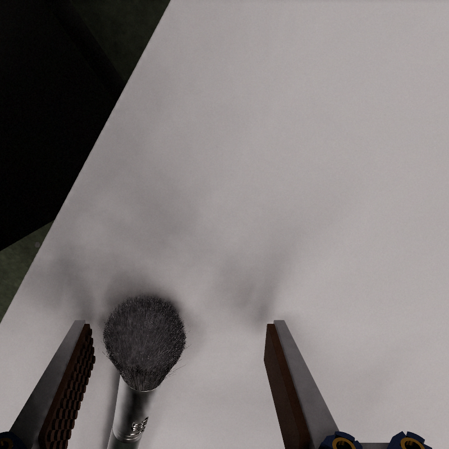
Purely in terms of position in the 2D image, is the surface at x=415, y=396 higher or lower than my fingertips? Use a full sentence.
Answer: The surface at x=415, y=396 is lower in the 2D image.
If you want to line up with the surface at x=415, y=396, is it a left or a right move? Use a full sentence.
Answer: To reach the surface at x=415, y=396, the hand has to go right.
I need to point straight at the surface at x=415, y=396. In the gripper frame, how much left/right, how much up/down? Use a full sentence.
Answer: The alignment correction needed for the surface at x=415, y=396 in the gripper's own frame is 128 mm right and 58 mm down.
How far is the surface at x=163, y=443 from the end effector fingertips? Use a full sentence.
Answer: The separation between the fingertips and the surface at x=163, y=443 measures 108 mm.
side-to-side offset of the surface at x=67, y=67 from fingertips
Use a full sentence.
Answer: In the left-right direction, the surface at x=67, y=67 is displaced from the claw by 127 mm left.
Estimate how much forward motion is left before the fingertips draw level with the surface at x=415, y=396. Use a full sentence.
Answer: Ignoring sideways offset, the surface at x=415, y=396 is ahead of the fingertips along the gripper's pointing direction by 13 mm.
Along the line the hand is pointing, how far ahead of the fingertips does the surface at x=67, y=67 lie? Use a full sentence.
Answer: Moving straight along its axis, the tool tip reaches the level of the surface at x=67, y=67 after 293 mm.
